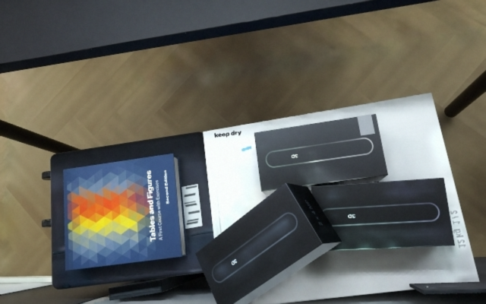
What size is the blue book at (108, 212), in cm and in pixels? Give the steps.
Physical size ≈ 24.1 cm
Edge pixels: (64, 218), (182, 204)
Size in pixels = √((182 − 64)² + (218 − 204)²) = 119 px
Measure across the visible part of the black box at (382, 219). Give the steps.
Physical size ≈ 10.0 cm
Edge pixels: (380, 181), (385, 248)
Size in pixels = √((385 − 380)² + (248 − 181)²) = 67 px
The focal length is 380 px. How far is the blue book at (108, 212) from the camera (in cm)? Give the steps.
Depth = focal length × physical size ÷ size in pixels = 380 × 24.1 ÷ 119 = 77.0 cm
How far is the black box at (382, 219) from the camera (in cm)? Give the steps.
Depth = focal length × physical size ÷ size in pixels = 380 × 10.0 ÷ 67 = 56.7 cm
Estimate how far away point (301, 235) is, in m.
0.530
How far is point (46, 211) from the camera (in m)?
1.365
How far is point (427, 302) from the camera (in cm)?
62.7
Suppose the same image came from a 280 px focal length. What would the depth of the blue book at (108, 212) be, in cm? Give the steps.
Depth = focal length × physical size ÷ size in pixels = 280 × 24.1 ÷ 119 = 56.7 cm
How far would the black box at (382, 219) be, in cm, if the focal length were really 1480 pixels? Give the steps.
Depth = focal length × physical size ÷ size in pixels = 1480 × 10.0 ÷ 67 = 220.9 cm
